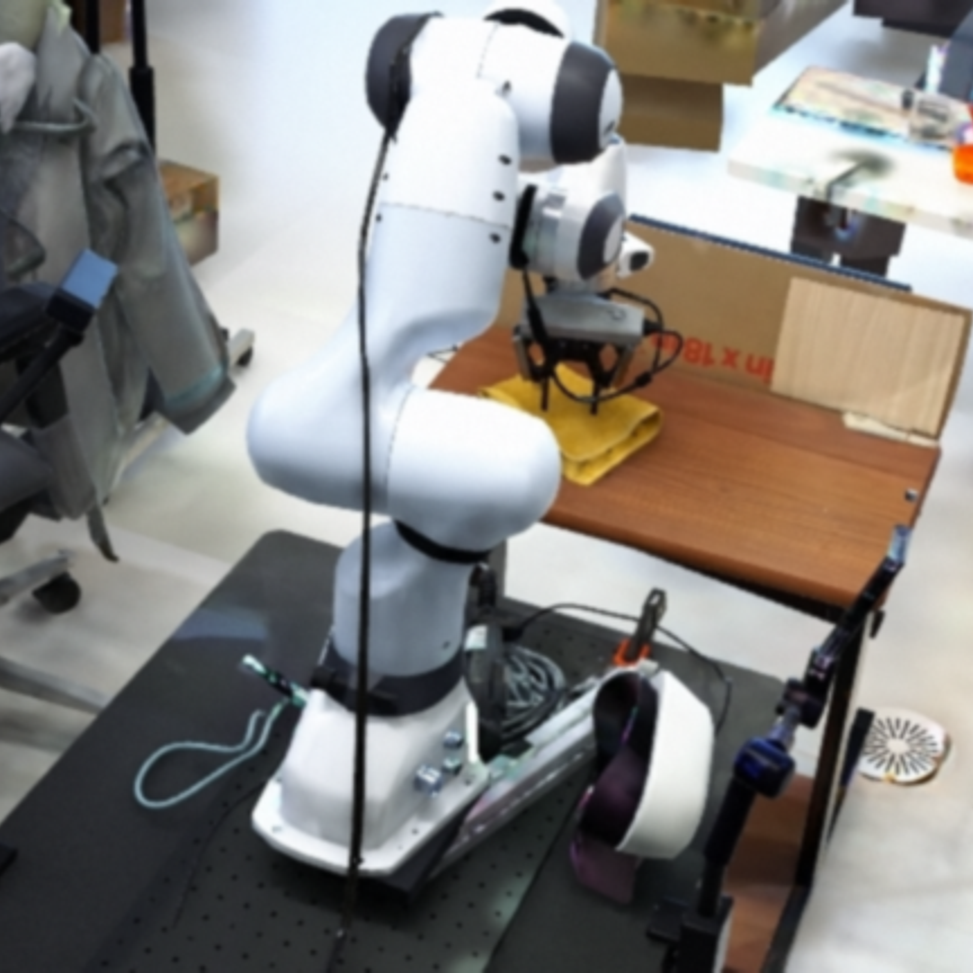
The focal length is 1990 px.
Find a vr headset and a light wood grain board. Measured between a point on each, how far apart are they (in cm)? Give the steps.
Vr headset: pixel (643, 820), depth ≈ 170.3 cm
Light wood grain board: pixel (866, 372), depth ≈ 241.0 cm
Gap across the image ≈ 48.3 cm
Depth gap = 241.0 - 170.3 = 70.7 cm
Straight-line distance = √(gap across the image² + depth gap²) = √(48.3² + 70.7²) = 85.6 cm
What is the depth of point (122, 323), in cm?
266.7
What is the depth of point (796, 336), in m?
2.422
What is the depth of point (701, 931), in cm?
172.7
